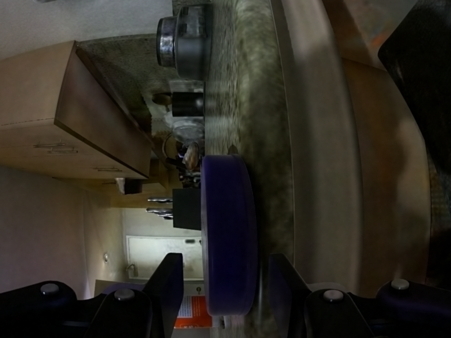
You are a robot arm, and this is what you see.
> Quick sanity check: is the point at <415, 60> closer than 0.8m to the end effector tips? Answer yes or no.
Yes.
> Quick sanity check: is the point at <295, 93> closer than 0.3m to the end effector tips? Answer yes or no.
Yes.
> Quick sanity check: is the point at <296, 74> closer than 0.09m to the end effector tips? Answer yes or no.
No.
